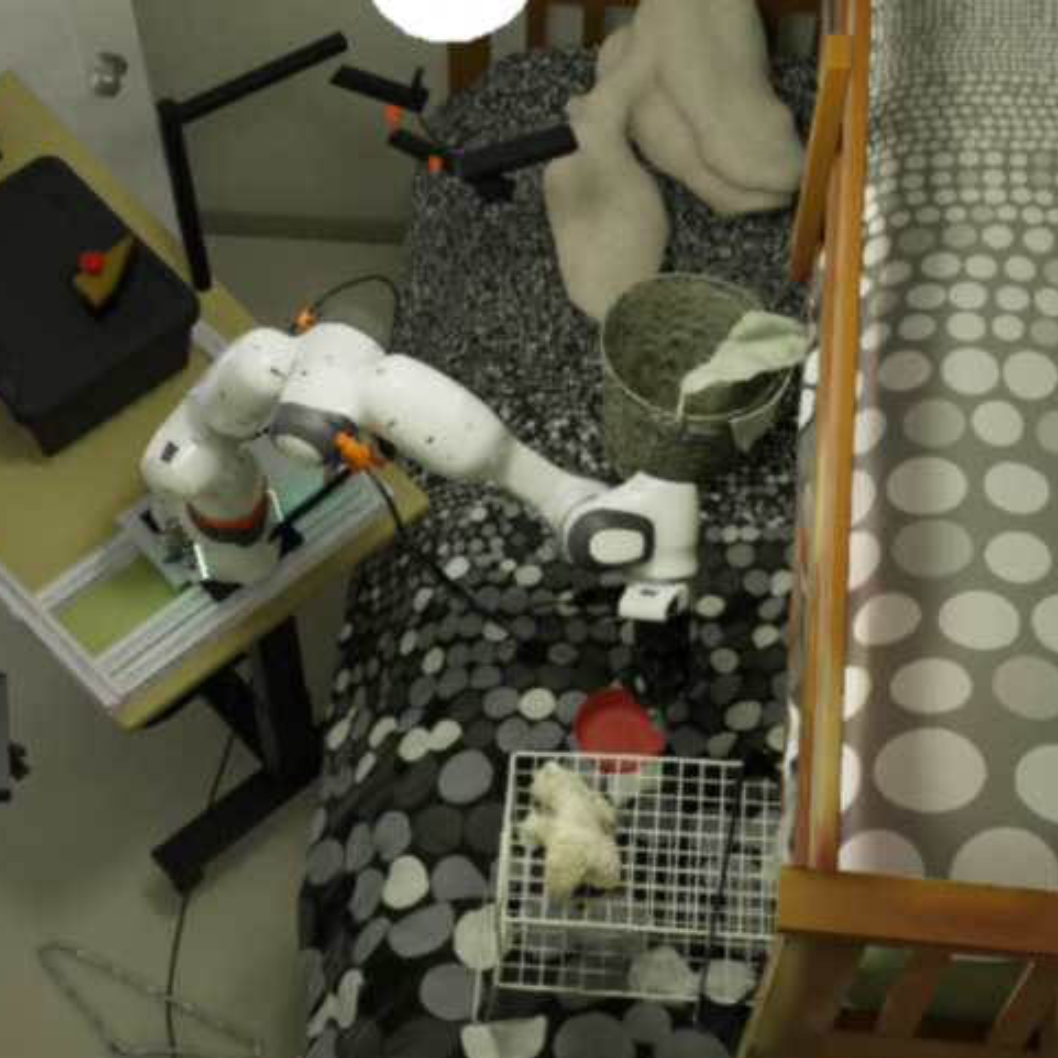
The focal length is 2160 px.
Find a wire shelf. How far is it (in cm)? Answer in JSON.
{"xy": [513, 788], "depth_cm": 281.0}
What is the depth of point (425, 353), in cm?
369.5
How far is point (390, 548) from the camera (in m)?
3.546
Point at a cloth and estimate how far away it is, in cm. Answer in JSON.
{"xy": [742, 361], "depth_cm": 311.7}
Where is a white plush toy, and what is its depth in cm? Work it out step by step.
Pixel: (586, 850)
Edges: (554, 763), (583, 877)
Apparent size = sqrt((583 - 554)^2 + (877 - 763)^2) = 118 px
True size ≈ 15.0 cm
Distance = focal length * true size / apparent size = 2160 * 15.0 / 118 = 274.6 cm
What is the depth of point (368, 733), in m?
3.371
